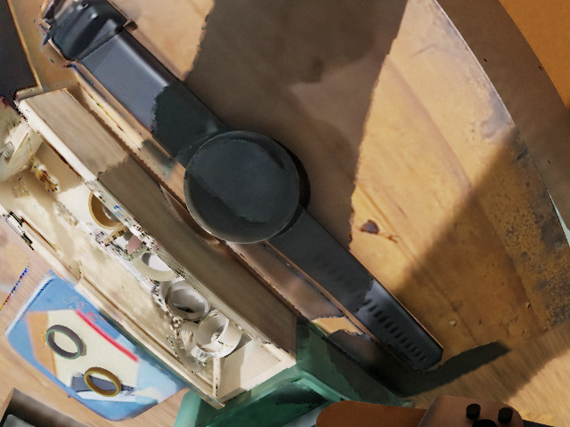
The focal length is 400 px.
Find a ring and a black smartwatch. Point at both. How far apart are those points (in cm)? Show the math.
Ring: at (227, 341), depth ≈ 16.6 cm
Black smartwatch: at (260, 196), depth ≈ 15.2 cm
Offset across the image ≈ 6.6 cm
Depth offset = 16.6 − 15.2 = 1.4 cm
Distance = √(offset across the image² + depth offset²) = √(6.6² + 1.4²) = 6.7 cm
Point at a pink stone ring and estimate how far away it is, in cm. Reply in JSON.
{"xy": [135, 244], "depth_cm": 16.2}
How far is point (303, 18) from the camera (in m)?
0.139
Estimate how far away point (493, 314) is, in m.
0.173
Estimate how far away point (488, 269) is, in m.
0.165
